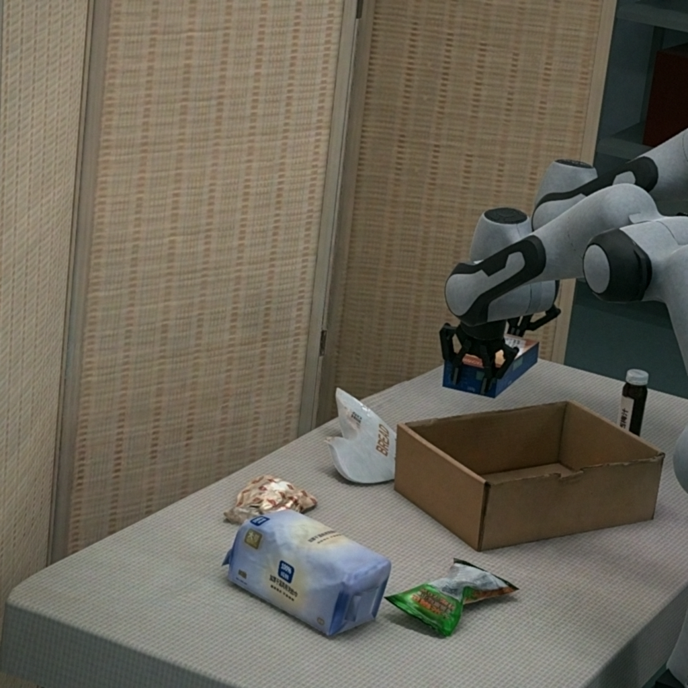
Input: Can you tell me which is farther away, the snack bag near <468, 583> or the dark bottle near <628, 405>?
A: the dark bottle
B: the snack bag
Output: A
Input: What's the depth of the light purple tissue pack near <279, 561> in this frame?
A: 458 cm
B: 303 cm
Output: B
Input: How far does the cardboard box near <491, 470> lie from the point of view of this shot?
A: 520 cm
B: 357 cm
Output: B
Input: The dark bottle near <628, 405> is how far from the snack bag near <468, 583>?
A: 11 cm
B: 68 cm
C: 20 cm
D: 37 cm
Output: B
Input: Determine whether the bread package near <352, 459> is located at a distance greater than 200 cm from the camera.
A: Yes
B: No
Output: A
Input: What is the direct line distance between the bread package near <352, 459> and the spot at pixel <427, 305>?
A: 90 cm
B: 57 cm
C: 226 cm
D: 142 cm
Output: A
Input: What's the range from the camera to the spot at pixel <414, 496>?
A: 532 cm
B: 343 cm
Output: B
